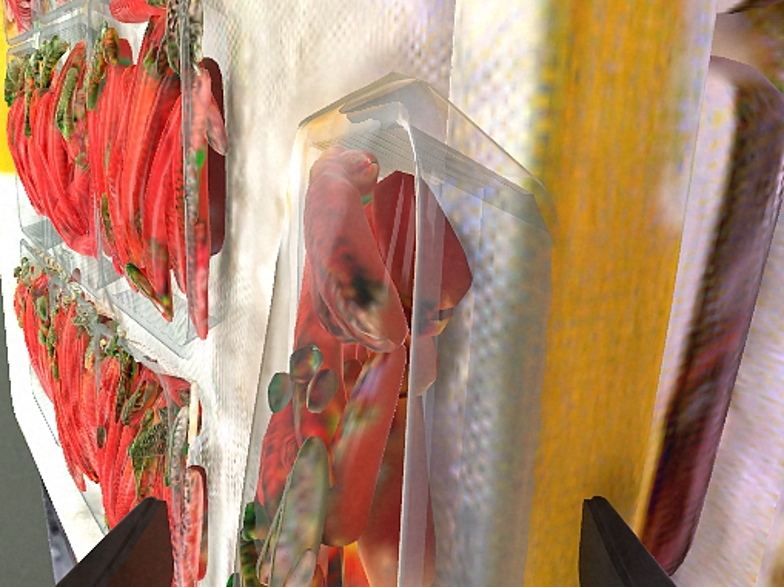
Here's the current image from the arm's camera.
Input: how far left-right is the chilies at pixel [151, 94] relative to the hand
Report lengths in cm. No need to be exact.
Output: left 8
Input: Which horizontal and vertical shift centers the end effector on the spot at [250, 159] in cm? No need to be exact.
Output: left 5; up 4
Input: How far from the tips of my gripper is the spot at [83, 486] in cm? No need to be exact.
Output: 40
Input: displacement to the spot at [656, 157], fingertip origin, gripper axes
Report lengths in cm. No need to be exact.
Output: right 4; up 5; forward 2
Input: What is the depth gap between the gripper fingertips and the chilies at pixel [151, 94], along the approach direction only in cm? No need to be exact.
Output: 16
Input: Would moving the gripper 30 centimetres in its pointing direction leave it still before the spot at [250, 159]? Answer yes or no.
Output: No.
